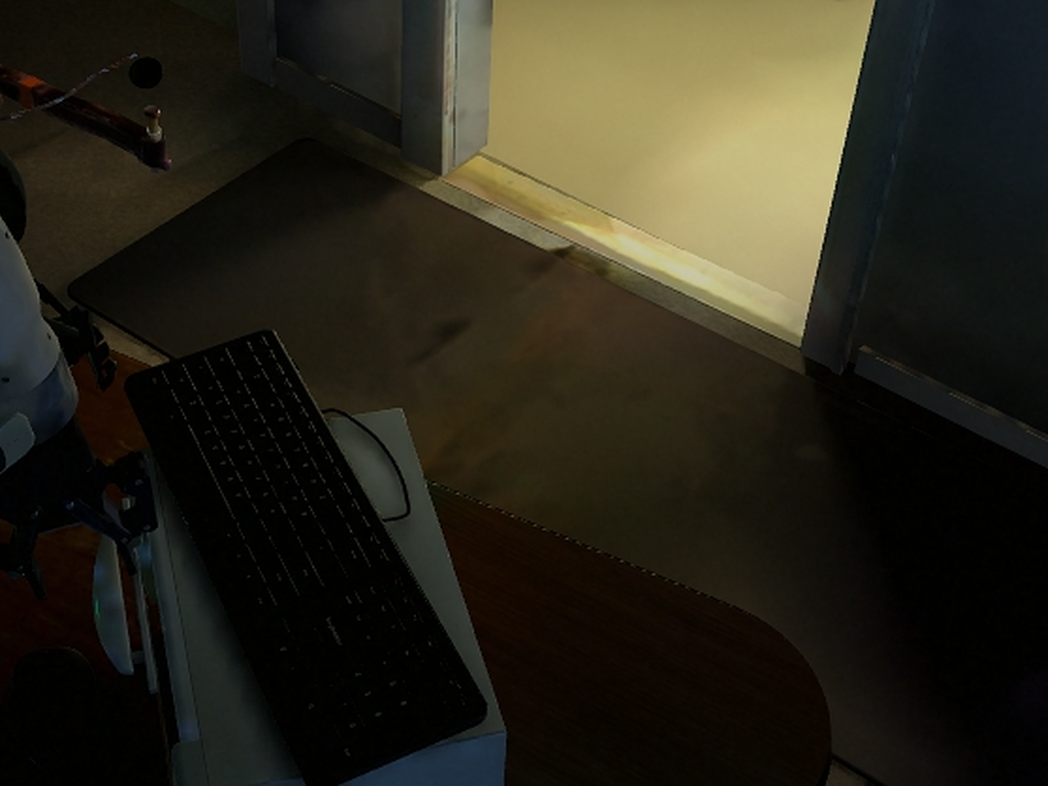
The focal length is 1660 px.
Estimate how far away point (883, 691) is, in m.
2.462
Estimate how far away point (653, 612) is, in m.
1.559
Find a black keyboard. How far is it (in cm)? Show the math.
Position in the image: (269, 501)
Edges: (216, 590), (379, 515)
Apparent size = sqrt((379 - 216)**2 + (590 - 515)**2) = 179 px
Actual size ~ 13.6 cm
Distance from the camera = focal length * actual size / apparent size = 1660 * 13.6 / 179 = 126.1 cm
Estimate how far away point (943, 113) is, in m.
2.636
